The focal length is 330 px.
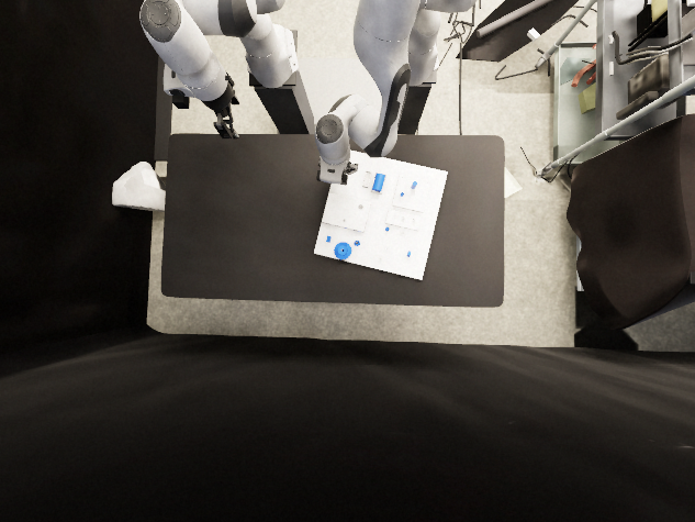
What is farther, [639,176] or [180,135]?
[639,176]

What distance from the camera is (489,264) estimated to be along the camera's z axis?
111.4cm

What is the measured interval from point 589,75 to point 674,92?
899 mm

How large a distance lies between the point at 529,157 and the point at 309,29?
155.3cm

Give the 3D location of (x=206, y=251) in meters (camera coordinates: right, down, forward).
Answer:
(-0.503, -0.036, 1.169)

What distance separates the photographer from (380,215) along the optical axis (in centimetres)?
113.5

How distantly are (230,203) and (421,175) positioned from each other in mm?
684

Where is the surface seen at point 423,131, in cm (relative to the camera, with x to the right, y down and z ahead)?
(45.2, -77.6, 196.0)

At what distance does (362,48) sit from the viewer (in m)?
0.644

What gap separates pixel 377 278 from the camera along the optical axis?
1132 millimetres

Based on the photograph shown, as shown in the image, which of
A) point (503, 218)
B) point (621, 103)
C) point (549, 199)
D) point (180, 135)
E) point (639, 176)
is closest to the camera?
point (503, 218)

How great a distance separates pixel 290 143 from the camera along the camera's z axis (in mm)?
1173

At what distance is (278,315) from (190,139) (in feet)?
3.579

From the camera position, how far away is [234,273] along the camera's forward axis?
1159 mm

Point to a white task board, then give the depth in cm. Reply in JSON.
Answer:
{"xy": [407, 212], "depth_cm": 113.1}

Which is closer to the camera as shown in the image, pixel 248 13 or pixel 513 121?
pixel 248 13

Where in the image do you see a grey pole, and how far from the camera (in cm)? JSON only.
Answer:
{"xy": [535, 3], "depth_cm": 191.2}

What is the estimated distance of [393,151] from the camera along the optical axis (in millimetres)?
1152

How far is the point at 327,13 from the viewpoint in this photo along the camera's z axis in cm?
203.0
